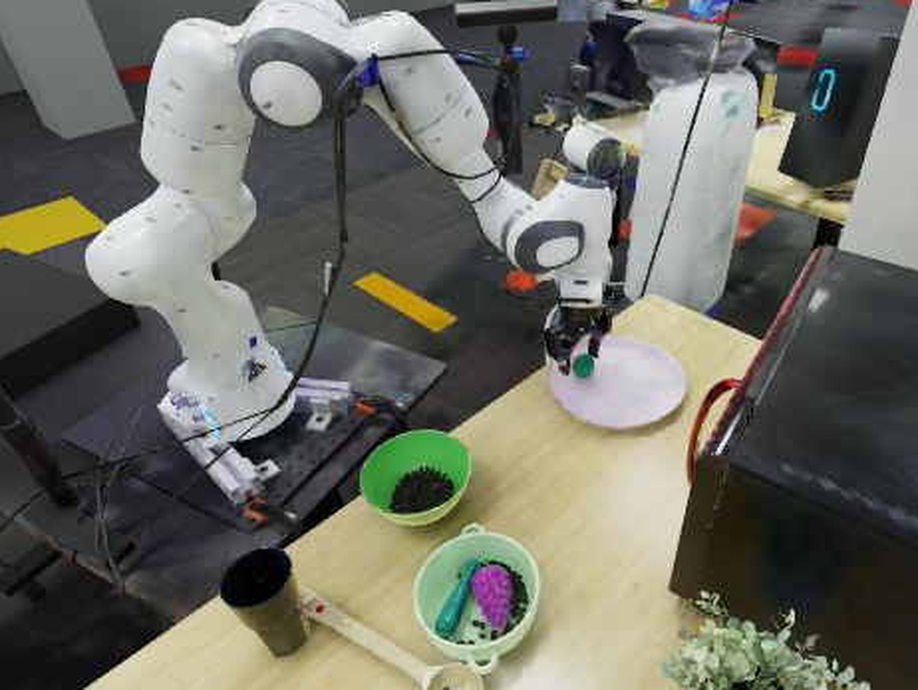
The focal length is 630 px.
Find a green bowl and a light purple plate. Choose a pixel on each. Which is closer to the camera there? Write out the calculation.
Green bowl: at (432, 446), depth ≈ 97.5 cm
Light purple plate: at (618, 380), depth ≈ 115.6 cm
Depths: 97.5 < 115.6
Answer: green bowl
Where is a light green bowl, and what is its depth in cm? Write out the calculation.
Position in the image: (446, 559)
Opposite edges: (433, 642), (522, 547)
Size in pixels = sqrt((522 - 433)^2 + (642 - 547)^2) = 130 px
Real size ≈ 15.7 cm
Depth = focal length * real size / size in pixels = 630 * 15.7 / 130 = 76.1 cm
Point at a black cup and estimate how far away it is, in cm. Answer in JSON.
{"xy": [257, 589], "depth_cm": 75.7}
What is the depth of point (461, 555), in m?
0.847
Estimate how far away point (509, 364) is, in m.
2.489
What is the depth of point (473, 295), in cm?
289.5
